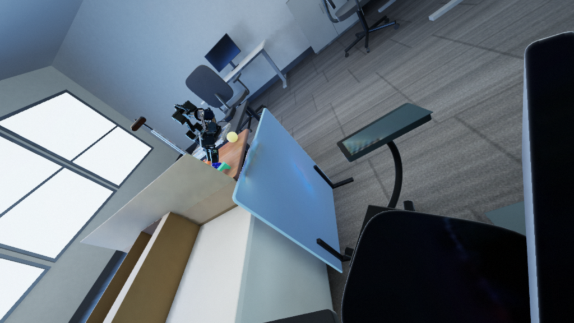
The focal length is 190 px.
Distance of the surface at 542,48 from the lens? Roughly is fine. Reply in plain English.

11 inches or so.

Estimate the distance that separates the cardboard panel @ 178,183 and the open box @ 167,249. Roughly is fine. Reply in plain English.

That's roughly 10 inches.

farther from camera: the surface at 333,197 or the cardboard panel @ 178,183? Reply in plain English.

The surface at 333,197 is further.

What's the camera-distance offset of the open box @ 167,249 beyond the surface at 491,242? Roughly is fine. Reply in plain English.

Roughly 14 inches farther from the camera.

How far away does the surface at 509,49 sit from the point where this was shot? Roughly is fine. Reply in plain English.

That's 44 inches.

